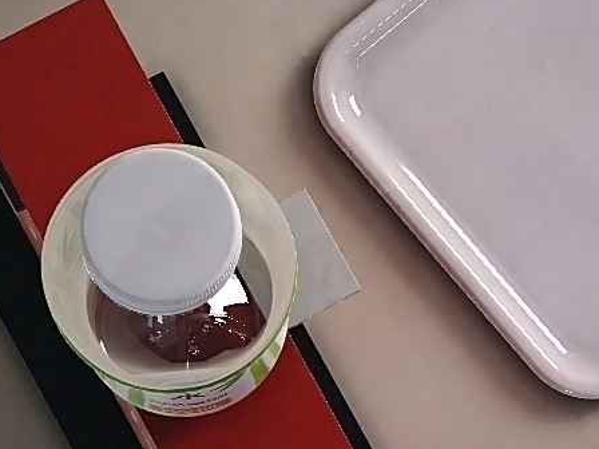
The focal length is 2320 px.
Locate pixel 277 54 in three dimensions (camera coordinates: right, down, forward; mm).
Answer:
(-9, -74, 1008)

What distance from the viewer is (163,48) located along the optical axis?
1.01 metres

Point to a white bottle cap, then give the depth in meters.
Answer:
(185, 253), 0.569 meters

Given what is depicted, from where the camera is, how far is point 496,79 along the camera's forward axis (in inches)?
39.72

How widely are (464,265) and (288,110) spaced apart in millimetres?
102

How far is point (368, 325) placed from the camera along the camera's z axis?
0.99 metres

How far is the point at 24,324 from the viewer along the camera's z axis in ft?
3.20

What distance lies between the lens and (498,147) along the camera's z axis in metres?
1.00

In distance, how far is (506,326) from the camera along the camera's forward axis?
3.224ft

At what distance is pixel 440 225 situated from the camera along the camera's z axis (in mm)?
992

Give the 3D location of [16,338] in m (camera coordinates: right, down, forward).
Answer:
(-0.118, 0.048, 0.974)

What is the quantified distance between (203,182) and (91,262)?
0.111 ft

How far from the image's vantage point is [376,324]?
99.2cm

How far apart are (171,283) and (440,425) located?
1.428 ft
